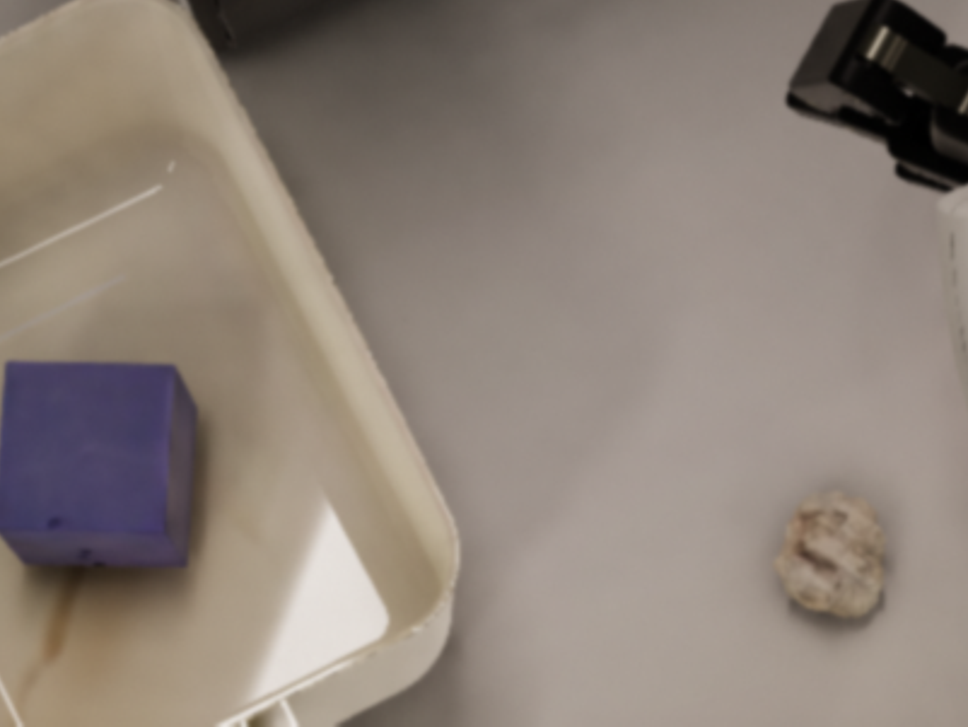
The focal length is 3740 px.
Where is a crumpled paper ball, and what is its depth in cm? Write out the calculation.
Location: (826, 554)
Edges: (818, 610), (848, 497)
Apparent size = √((848 - 818)² + (610 - 497)²) = 117 px
Physical size ≈ 4.0 cm
Distance from the camera = focal length · physical size / apparent size = 3740 · 4.0 / 117 = 127.9 cm
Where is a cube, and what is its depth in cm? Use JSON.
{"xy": [56, 477], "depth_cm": 126.5}
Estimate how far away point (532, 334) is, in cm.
134.5
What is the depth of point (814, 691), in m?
1.303
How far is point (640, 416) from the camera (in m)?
1.335
